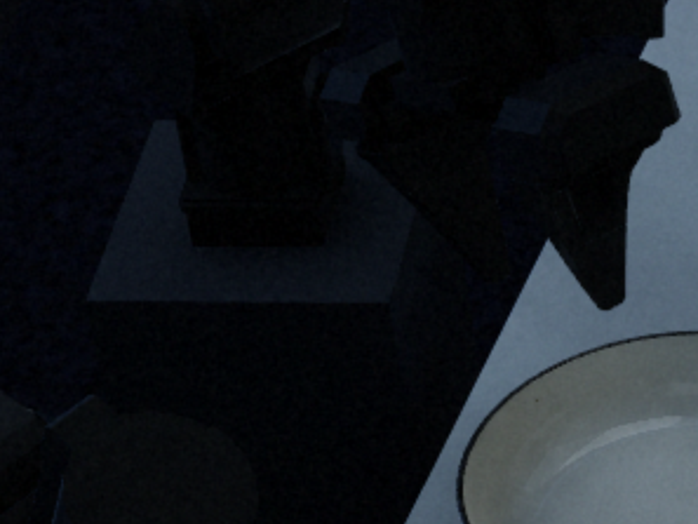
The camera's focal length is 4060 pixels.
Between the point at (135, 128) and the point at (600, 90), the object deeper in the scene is the point at (135, 128).
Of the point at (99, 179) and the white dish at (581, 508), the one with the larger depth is the point at (99, 179).
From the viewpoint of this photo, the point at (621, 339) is 1.7 m away.
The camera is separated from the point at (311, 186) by 1.8 m.
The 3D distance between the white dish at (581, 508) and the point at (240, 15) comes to 0.3 m.
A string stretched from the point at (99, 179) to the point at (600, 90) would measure 1.7 m.
